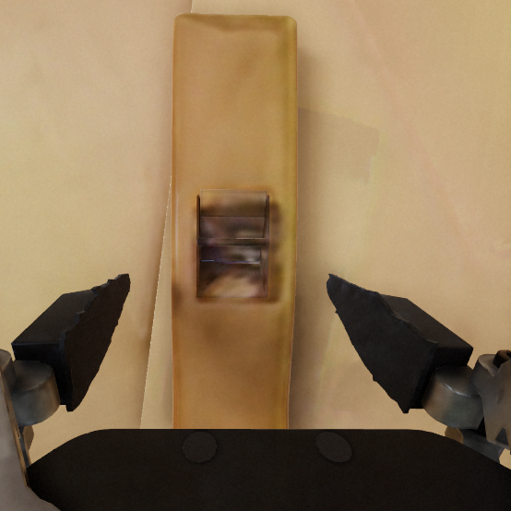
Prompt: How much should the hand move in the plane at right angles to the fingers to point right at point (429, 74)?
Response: Approximately 10.7 cm to the right and 8.9 cm up.

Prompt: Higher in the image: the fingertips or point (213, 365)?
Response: In the image, the fingertips appear higher than point (213, 365).

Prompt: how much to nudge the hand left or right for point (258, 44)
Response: Should be 1.4 cm to the right.

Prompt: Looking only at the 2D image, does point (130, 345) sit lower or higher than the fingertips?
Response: Point (130, 345) is lower in the 2D image.

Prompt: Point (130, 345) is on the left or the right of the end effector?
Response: Left, as far as I can tell.

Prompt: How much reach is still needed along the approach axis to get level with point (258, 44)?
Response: I'd say 3.6 cm.

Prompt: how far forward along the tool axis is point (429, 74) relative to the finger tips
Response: I'd say 5.8 cm.

